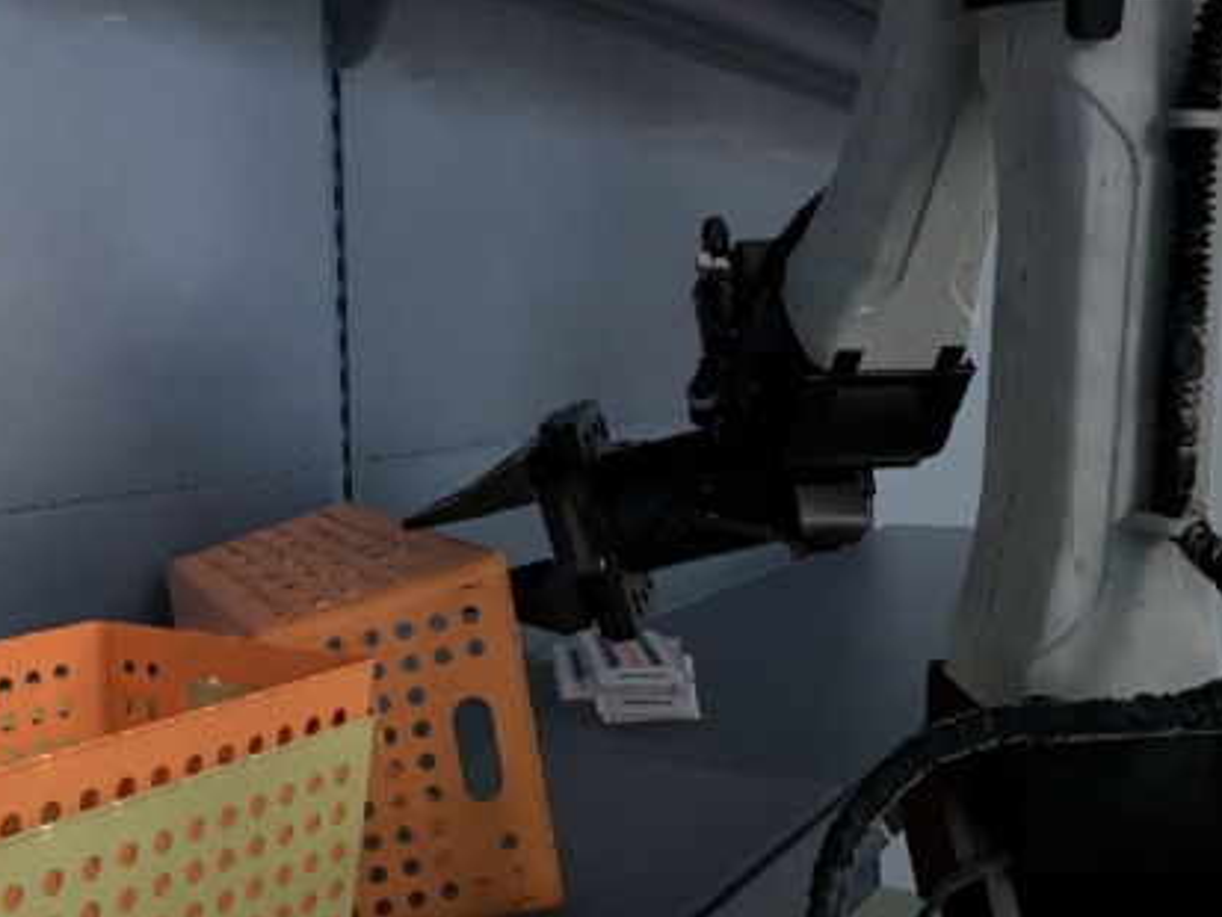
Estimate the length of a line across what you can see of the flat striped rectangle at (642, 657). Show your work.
True size ≈ 6.4 cm
Edge pixels: (586, 660), (676, 656)
Apparent size = √((676 - 586)² + (660 - 656)²) = 90 px
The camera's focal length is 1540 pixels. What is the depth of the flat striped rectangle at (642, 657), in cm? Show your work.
Distance from the camera = focal length · true size / apparent size = 1540 · 6.4 / 90 = 109.5 cm
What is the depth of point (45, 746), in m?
0.67
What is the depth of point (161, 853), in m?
0.51
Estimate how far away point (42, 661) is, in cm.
67.2
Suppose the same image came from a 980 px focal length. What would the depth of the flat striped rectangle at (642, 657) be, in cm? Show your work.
Distance from the camera = focal length · true size / apparent size = 980 · 6.4 / 90 = 69.7 cm
